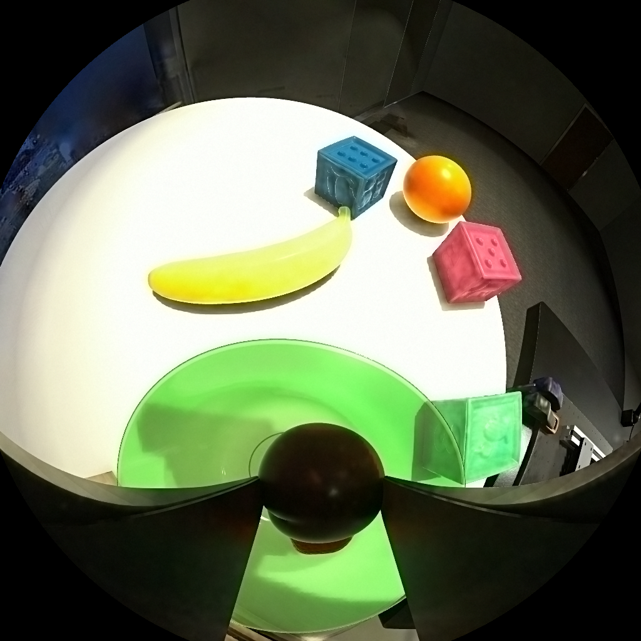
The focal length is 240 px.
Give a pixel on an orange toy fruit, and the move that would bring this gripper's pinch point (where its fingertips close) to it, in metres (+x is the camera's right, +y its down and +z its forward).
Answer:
(441, 199), offset (0.109, -0.174, 0.098)

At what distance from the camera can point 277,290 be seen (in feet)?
0.522

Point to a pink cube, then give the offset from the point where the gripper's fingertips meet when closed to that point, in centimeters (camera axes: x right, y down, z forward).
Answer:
[484,251], offset (13.4, -12.2, 8.0)

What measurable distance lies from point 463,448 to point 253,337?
6.36 inches

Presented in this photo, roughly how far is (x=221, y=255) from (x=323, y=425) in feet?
0.425

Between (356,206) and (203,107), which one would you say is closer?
(356,206)

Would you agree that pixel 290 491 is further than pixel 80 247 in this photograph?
No

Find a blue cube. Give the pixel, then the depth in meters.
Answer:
(352, 166), 0.173 meters

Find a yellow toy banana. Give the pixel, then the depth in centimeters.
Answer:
(318,249), 15.8 centimeters

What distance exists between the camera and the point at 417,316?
18.8cm

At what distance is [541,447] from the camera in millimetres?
207

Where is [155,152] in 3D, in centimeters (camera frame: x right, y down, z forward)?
(-26.1, -26.6, 24.6)

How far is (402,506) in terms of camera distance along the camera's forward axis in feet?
0.168

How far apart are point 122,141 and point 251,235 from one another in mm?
462

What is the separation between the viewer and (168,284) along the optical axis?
5.86 inches

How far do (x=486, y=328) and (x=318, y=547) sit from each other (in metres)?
0.224

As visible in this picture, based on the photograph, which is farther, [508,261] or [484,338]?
[484,338]

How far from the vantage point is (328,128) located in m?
0.280

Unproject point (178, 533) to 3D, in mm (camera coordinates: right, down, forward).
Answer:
(-24, 36, 24)

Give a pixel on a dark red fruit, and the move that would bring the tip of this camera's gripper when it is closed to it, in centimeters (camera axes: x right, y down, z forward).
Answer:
(318, 469), offset (0.0, -1.8, -1.2)

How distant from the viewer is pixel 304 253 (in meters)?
0.154

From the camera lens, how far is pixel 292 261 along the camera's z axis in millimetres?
152
